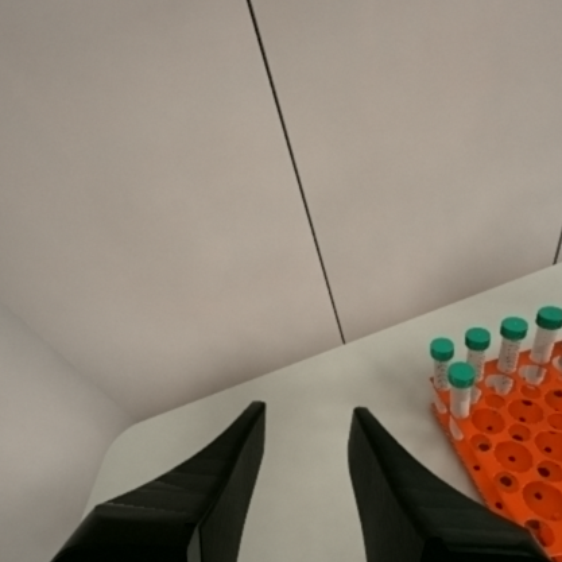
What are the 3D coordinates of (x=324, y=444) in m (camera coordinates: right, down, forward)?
(0.060, 0.217, 0.341)

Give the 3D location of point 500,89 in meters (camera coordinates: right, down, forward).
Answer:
(0.280, -0.228, 0.382)

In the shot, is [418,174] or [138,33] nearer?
[138,33]

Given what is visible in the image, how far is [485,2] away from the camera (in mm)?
348

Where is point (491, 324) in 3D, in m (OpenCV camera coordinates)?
(0.332, 0.074, 0.415)

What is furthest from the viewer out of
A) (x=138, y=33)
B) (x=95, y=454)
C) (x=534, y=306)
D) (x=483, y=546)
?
(x=95, y=454)

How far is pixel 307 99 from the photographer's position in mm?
371

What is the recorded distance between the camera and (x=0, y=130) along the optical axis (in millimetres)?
362

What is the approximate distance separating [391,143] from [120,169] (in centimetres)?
33.0

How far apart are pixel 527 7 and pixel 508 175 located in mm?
176

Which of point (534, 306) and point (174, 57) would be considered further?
point (534, 306)

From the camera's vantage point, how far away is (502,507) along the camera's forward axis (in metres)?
0.22

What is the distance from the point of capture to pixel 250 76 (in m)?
0.36

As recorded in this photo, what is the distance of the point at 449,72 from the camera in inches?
14.59

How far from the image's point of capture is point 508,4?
0.35m

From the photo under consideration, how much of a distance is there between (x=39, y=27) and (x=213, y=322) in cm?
35.1

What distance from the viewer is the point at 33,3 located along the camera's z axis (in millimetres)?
328

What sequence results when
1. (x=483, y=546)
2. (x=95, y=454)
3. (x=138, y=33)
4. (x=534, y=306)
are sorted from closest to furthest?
(x=483, y=546)
(x=138, y=33)
(x=534, y=306)
(x=95, y=454)

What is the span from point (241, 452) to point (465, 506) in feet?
0.18

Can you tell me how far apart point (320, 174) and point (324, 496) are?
393 millimetres

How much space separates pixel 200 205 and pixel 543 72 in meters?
0.46

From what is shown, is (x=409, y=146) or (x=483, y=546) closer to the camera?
(x=483, y=546)

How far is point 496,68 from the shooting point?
0.37m
